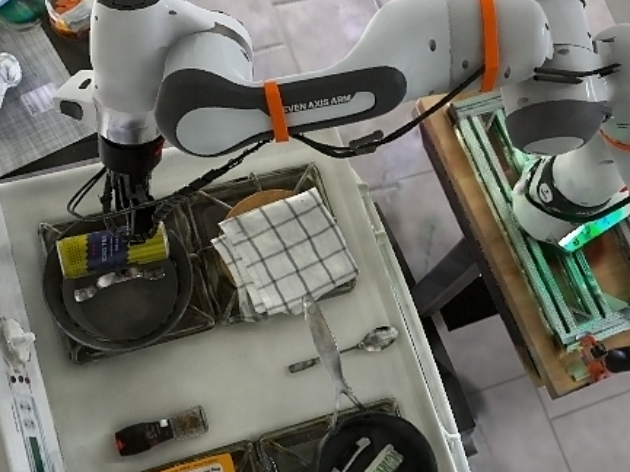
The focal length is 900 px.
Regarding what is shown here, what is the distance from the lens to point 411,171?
2.483m

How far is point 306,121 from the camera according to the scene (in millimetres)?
934

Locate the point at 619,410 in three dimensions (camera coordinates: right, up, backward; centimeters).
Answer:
(80.3, -46.0, -235.0)

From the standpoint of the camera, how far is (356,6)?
8.630ft

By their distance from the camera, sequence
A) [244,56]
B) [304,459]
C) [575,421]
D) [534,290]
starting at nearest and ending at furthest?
[244,56] < [304,459] < [534,290] < [575,421]

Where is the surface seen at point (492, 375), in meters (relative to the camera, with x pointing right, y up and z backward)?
(0.462, -0.363, -2.324)

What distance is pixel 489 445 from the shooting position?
2.261 metres

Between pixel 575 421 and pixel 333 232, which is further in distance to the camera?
pixel 575 421

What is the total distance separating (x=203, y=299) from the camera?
4.370ft

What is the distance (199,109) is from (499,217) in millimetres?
875

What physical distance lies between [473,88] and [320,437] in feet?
1.944

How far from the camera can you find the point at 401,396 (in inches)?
52.49

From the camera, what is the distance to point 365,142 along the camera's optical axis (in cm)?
95.2

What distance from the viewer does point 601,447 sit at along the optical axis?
2307 mm

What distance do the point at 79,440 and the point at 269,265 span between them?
36.0 centimetres

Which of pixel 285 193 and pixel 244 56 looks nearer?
pixel 244 56

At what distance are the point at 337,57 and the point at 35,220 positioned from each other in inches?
55.41
